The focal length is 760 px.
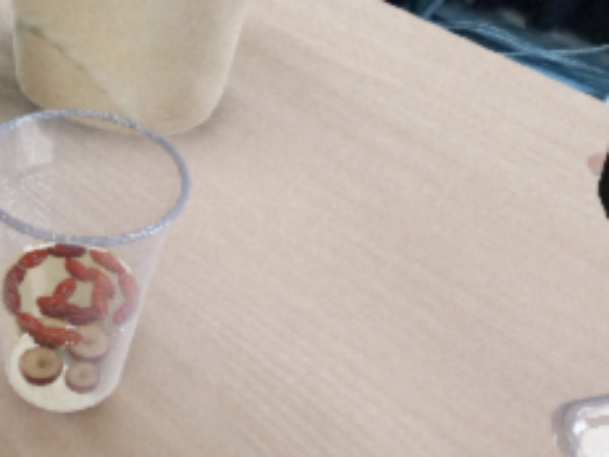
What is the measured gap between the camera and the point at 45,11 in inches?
14.52

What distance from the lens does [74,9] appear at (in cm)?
36.4

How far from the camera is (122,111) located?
15.85 inches

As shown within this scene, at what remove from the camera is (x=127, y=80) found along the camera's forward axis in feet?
1.28

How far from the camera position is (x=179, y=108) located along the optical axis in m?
0.41

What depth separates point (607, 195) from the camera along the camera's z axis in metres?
0.26

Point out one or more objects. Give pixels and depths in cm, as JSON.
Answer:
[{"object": "clear plastic cup", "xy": [80, 305], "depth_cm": 23.0}, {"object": "small cream bin", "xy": [143, 14], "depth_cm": 36.4}]

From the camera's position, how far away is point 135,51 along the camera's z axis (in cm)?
37.7
